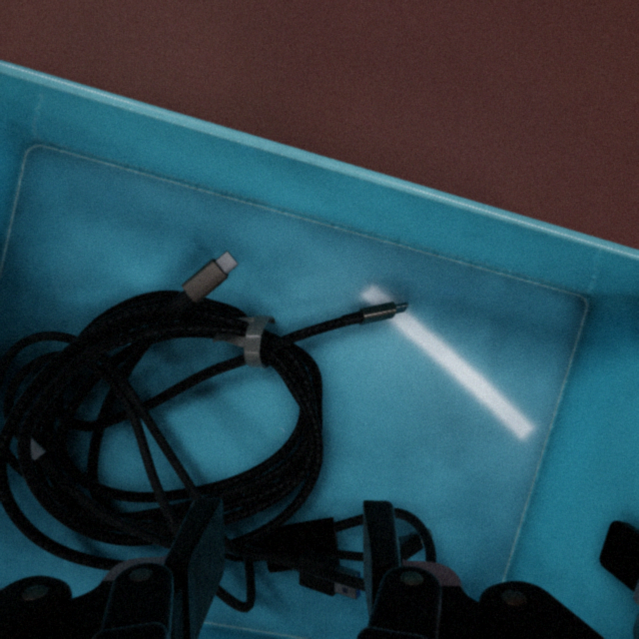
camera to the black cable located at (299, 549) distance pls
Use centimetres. 28.0 cm.
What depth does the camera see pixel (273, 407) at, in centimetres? 28.2 cm.
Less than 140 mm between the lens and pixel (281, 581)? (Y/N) N.
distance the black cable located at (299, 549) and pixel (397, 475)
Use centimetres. 6.3 cm.
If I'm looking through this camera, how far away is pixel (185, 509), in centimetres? 27.3 cm.
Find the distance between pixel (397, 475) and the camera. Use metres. 0.295 m.
